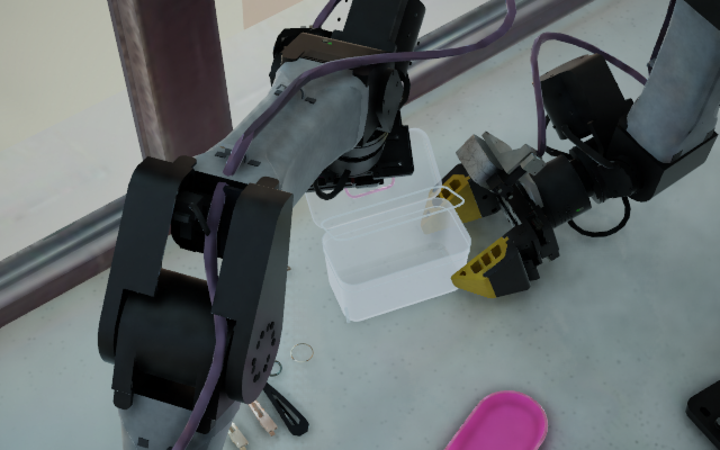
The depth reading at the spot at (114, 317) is 74.4 cm.
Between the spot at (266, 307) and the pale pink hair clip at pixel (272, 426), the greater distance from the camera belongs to the pale pink hair clip at pixel (272, 426).
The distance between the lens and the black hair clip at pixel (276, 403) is 112.1 cm.
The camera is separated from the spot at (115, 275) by 74.2 cm.
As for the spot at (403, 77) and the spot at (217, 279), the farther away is the spot at (403, 77).
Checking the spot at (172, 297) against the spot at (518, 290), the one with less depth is the spot at (172, 297).
